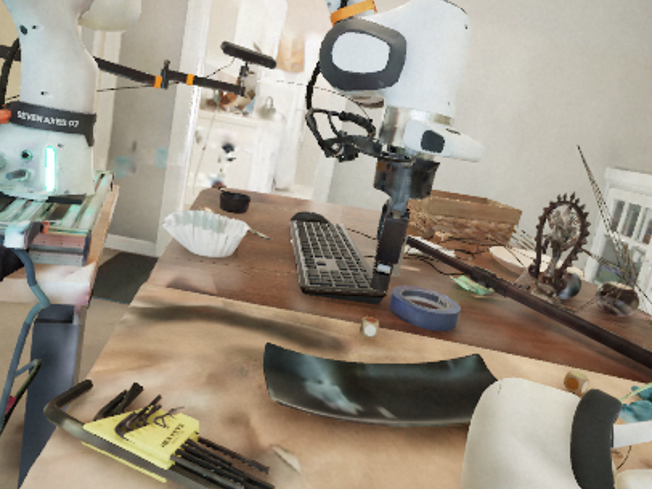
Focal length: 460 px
<question>How far does the camera sit from pixel (207, 372)? Answer in cm. A rough figure will do.</question>
<answer>48</answer>
<question>Estimate depth: the spiky dark sculpture at (556, 226). Answer in cm. A rough figure will do.</question>
<answer>89</answer>
<question>Am I right that the curved black tray at (288, 386) is closer to the camera than the black keyboard at (336, 279), or not? (Y/N)</question>
<answer>Y</answer>
<question>In terms of depth, which comes first from the camera: pixel (268, 324) or pixel (60, 464)?</question>
<answer>pixel (60, 464)</answer>
